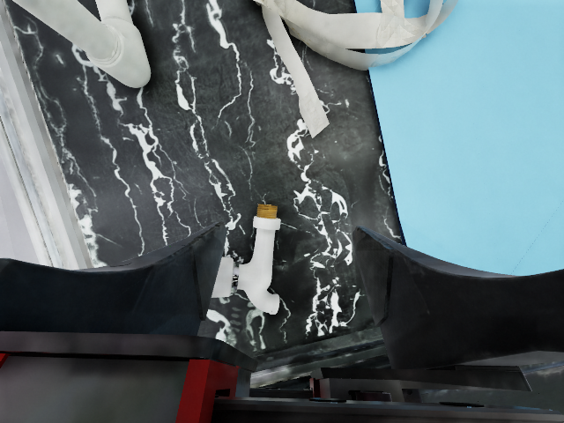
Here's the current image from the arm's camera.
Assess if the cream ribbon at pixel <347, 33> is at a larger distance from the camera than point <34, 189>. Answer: Nope
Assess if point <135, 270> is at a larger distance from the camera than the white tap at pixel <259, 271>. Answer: Nope
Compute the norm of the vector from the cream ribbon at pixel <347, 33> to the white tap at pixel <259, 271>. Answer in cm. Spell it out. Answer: Twenty-three centimetres
